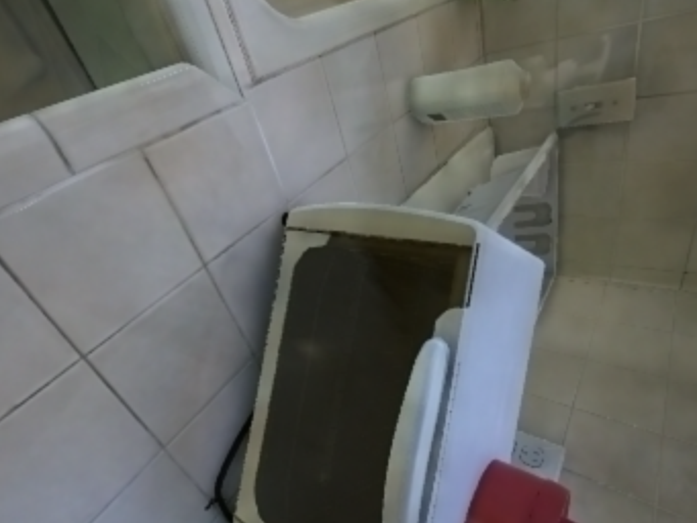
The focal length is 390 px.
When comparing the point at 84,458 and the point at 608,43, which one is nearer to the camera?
the point at 84,458

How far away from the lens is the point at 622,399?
65.5cm

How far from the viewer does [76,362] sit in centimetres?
24.9

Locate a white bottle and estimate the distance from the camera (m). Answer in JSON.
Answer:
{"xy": [477, 88], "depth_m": 0.499}

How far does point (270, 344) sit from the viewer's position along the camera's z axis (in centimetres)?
35.5

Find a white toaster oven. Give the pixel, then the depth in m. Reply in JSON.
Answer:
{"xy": [381, 409], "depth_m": 0.286}

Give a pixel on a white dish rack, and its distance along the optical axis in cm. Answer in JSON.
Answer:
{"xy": [524, 184], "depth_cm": 61.2}

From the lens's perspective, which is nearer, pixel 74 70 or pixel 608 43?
pixel 74 70

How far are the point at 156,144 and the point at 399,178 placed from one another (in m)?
0.359

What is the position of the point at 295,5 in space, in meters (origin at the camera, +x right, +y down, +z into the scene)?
(-0.094, -0.406, 0.615)

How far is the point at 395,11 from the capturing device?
505 millimetres

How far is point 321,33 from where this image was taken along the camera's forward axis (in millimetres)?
403

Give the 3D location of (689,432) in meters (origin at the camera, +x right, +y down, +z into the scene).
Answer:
(0.478, 0.246, 0.593)

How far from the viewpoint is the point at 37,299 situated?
228mm

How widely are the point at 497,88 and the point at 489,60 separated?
1.087 feet

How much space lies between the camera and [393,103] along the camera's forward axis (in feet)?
1.735

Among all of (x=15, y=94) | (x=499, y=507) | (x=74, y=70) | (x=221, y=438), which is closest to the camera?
(x=499, y=507)

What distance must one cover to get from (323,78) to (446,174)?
1.082ft

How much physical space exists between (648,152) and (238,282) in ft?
2.424

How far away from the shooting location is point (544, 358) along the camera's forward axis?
752 mm
